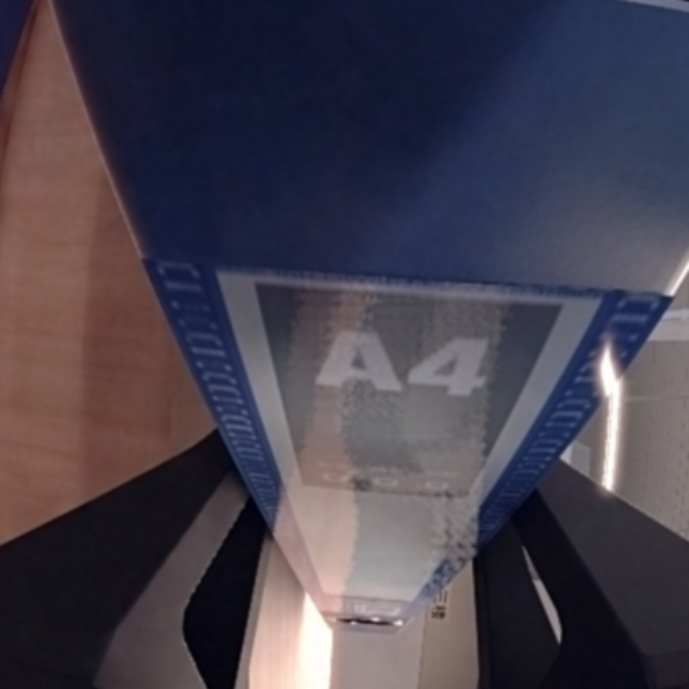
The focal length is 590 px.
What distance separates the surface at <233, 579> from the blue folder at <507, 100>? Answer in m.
0.093 metres
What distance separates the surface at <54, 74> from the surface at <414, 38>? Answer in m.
0.723 metres
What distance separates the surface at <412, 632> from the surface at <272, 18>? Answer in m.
1.391 metres
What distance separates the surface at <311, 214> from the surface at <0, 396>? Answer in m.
0.685 metres
